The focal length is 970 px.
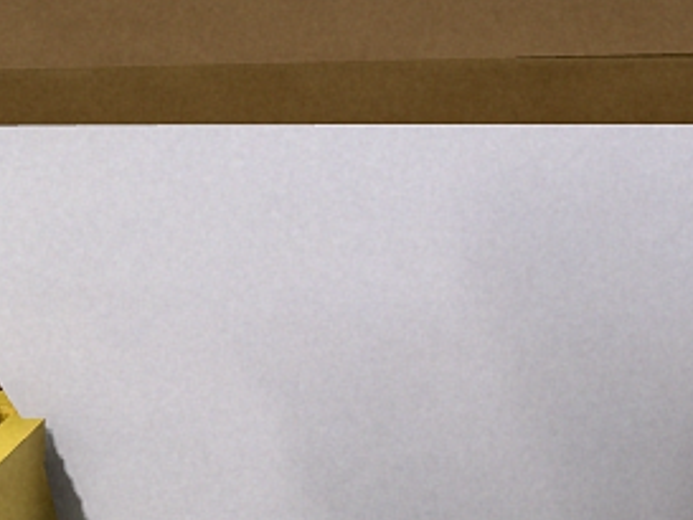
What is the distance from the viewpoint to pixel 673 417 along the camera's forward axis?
8.4cm

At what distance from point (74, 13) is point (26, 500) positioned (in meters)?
0.114

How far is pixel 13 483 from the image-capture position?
0.265 feet

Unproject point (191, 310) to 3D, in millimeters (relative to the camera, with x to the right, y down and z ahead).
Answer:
(-13, 4, 85)

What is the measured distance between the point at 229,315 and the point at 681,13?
0.118m

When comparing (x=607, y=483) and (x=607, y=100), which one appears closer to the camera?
(x=607, y=483)

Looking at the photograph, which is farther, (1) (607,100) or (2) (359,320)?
(1) (607,100)

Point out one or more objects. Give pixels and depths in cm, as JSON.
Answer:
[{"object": "card insert", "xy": [404, 333], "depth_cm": 8.4}]

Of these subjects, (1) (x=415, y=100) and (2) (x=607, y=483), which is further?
(1) (x=415, y=100)

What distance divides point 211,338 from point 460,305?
0.071ft

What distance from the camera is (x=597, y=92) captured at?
197 mm

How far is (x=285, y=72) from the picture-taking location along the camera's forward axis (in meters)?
0.189

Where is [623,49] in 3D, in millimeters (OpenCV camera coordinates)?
(51, -38, 174)

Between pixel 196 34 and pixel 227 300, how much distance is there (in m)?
0.103

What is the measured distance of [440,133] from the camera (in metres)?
0.083

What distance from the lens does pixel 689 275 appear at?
0.083 m

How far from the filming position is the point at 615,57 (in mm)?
178

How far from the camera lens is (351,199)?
0.083 meters
